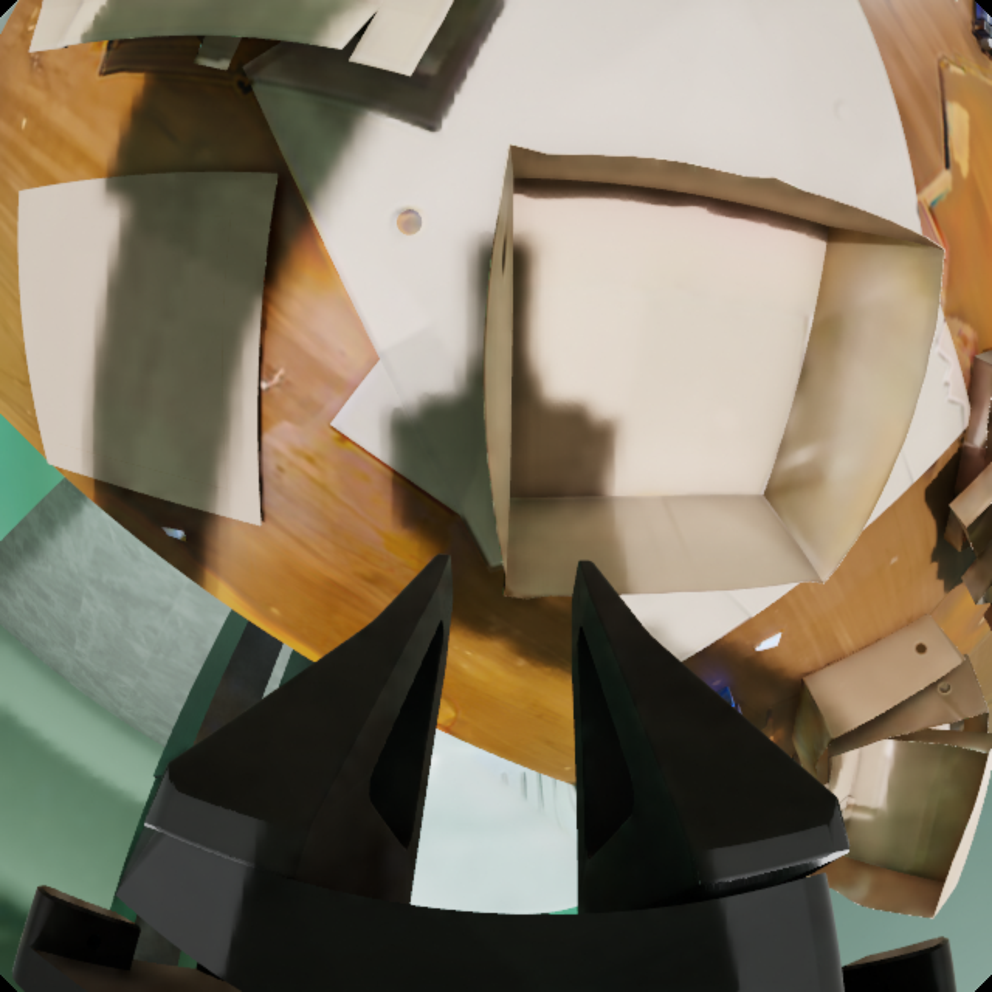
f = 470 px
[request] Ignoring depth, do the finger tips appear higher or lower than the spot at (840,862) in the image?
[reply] Higher.
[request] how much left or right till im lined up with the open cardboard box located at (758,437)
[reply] Right: 123 mm.
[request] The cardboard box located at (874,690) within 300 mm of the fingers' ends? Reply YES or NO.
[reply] NO.
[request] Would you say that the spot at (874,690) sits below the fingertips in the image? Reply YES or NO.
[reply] YES.
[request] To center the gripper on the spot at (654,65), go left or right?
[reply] Right.
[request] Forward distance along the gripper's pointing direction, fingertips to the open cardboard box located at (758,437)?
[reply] 124 mm.
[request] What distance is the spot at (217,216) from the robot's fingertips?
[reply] 200 mm.
